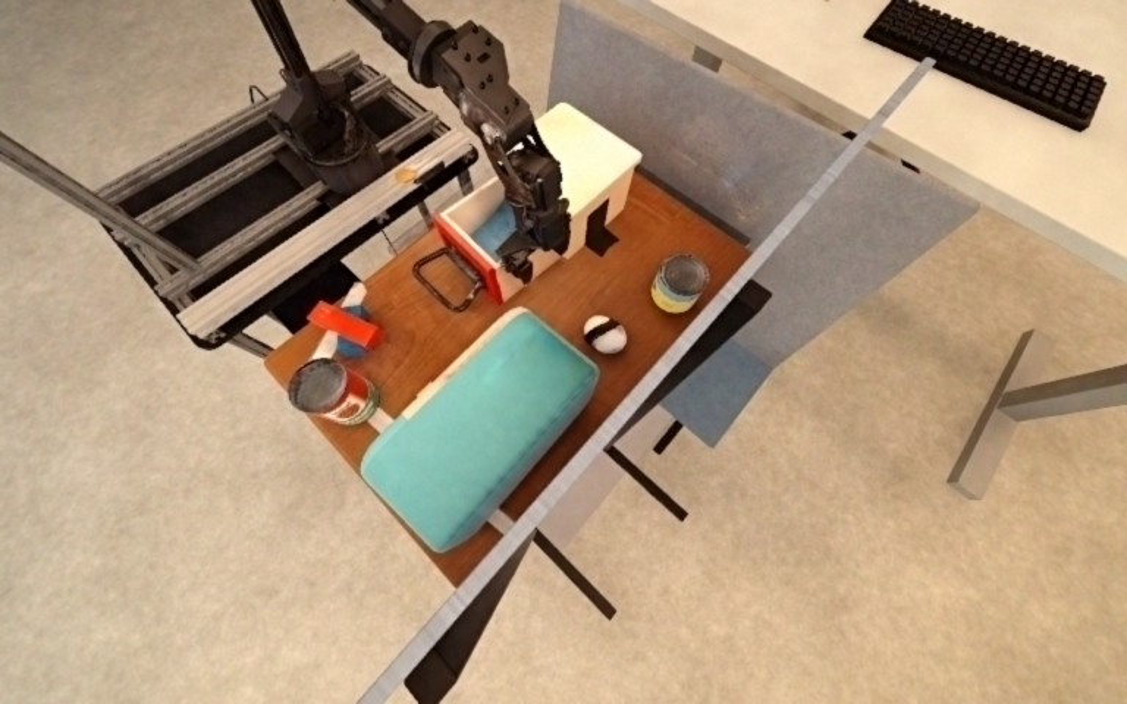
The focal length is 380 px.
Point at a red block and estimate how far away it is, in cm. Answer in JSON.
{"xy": [361, 333], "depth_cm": 46.9}
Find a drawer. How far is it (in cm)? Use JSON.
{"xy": [454, 217], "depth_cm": 50.0}
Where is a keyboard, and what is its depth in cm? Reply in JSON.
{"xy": [994, 69], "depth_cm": 61.2}
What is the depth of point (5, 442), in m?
1.086
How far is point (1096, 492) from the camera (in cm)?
109.3
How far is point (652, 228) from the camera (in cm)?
58.6
